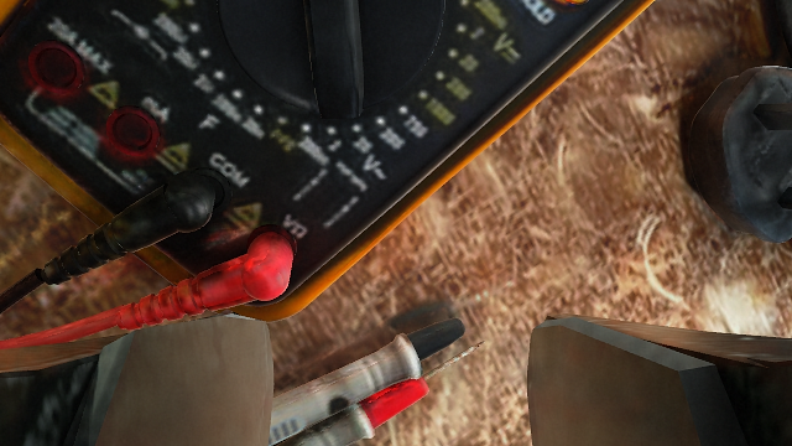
how far the black tipped rod at (x=402, y=356) from gripper fingers
In inches, please. Use a full sentence.

The gap between the jaw tips and the black tipped rod at (x=402, y=356) is about 5 inches.

tool tip to point (x=306, y=42), distance please
In inches, please. Use a full sentence.

The separation between the fingertips and point (x=306, y=42) measures 3 inches.

What is the Euclidean distance from the gripper fingertips to point (x=353, y=205) (inches)? Use a full sentence.

Point (x=353, y=205) is located 3 inches from the end effector's fingertips.

